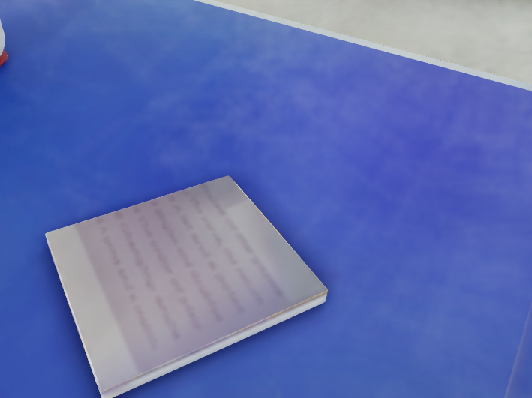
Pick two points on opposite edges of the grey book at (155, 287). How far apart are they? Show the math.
True size ≈ 19.1 cm
Edges: (73, 317), (286, 241)
Size in the image = √((286 - 73)² + (317 - 241)²) = 226 px
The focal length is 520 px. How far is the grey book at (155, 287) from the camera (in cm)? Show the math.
Distance = focal length · true size / size in the image = 520 · 19.1 / 226 = 43.9 cm
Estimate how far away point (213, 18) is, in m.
0.884
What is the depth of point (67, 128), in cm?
63.4
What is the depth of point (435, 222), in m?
0.501
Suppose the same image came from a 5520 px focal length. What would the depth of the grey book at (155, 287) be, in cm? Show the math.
Distance = focal length · true size / size in the image = 5520 · 19.1 / 226 = 466.5 cm
